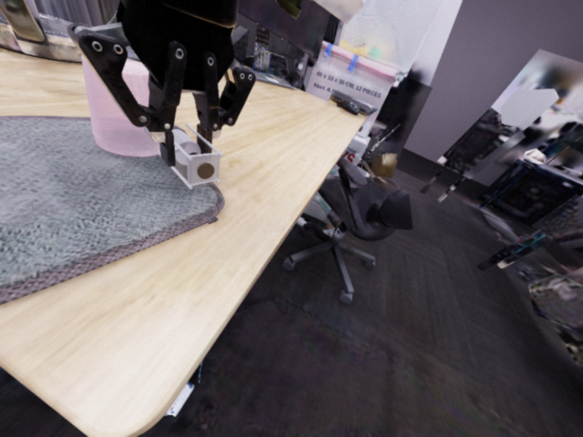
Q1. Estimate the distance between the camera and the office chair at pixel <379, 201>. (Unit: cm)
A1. 95.1

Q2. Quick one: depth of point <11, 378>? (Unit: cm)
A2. 54.7

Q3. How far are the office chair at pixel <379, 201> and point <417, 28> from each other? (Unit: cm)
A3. 80.8

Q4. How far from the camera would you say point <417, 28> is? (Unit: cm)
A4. 91.1

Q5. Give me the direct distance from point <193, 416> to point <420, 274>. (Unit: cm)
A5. 146.0

